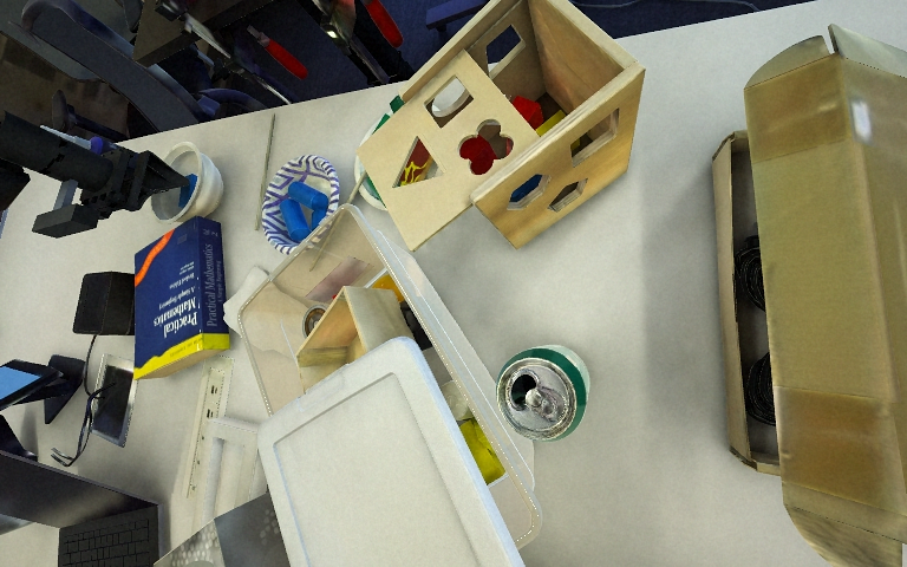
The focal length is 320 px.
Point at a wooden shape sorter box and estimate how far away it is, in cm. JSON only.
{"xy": [604, 113], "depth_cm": 22.4}
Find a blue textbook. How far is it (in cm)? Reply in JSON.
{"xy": [189, 274], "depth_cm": 54.0}
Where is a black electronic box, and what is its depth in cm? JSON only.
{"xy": [98, 311], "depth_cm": 59.3}
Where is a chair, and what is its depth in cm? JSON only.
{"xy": [173, 103], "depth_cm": 102.3}
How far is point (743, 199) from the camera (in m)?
0.271
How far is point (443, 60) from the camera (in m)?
0.275
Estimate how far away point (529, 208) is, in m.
0.291
